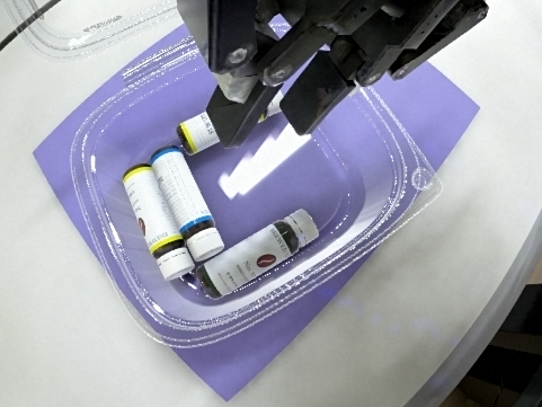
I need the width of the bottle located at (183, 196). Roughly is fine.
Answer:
approximately 0.02 meters
